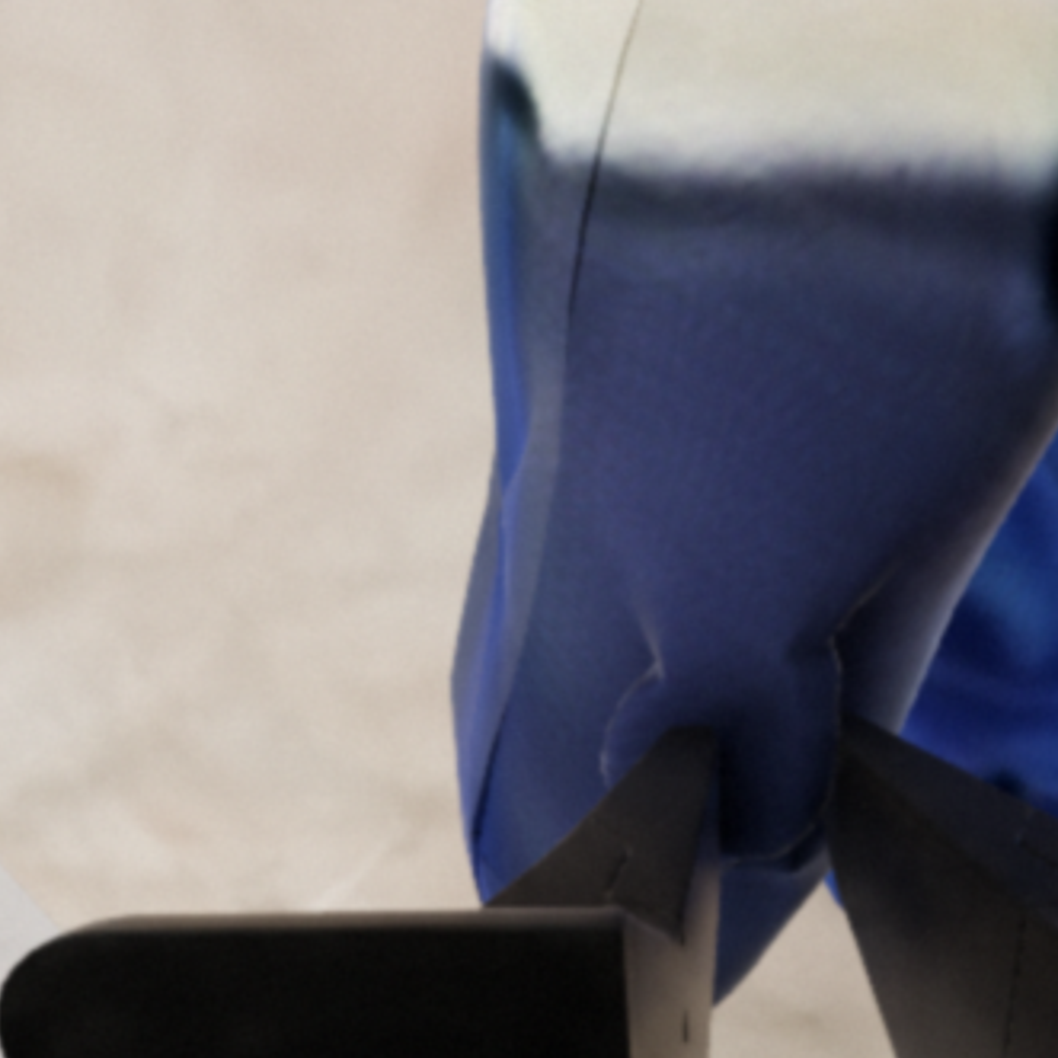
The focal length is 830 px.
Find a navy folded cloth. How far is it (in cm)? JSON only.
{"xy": [723, 91], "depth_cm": 7.4}
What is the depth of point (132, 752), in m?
0.475
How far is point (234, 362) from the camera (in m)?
0.337
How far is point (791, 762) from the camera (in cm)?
9.2
